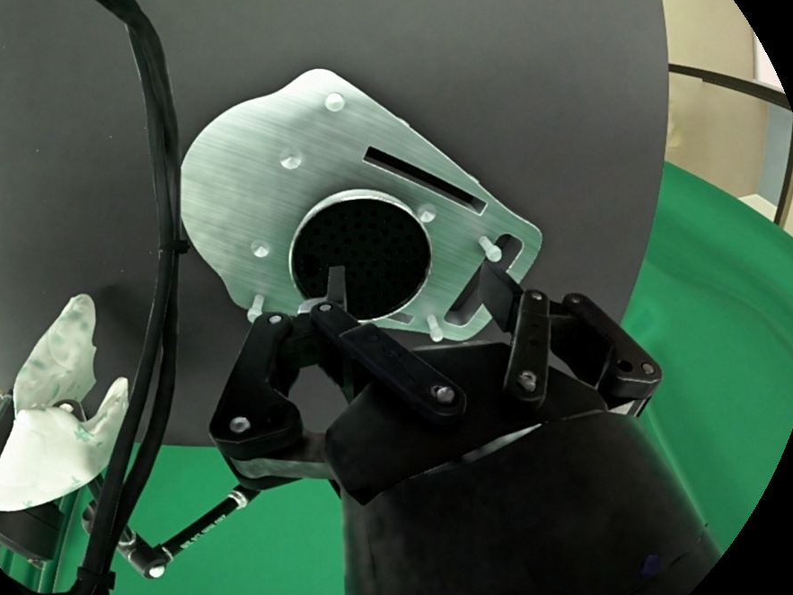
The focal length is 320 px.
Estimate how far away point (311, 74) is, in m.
0.162
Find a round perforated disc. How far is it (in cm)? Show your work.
Location: (379, 270)
Endpoints: (302, 229), (421, 280)
Apparent size = sqrt((421 - 302)^2 + (280 - 229)^2) = 129 px
Real size: about 8.2 cm
Depth = focal length * real size / apparent size = 320 * 8.2 / 129 = 20.3 cm
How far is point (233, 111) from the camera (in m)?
0.170
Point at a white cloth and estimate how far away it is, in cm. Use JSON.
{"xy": [55, 368], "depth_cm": 14.8}
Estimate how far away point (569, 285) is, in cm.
29.2
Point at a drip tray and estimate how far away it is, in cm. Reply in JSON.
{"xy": [331, 199], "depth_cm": 17.5}
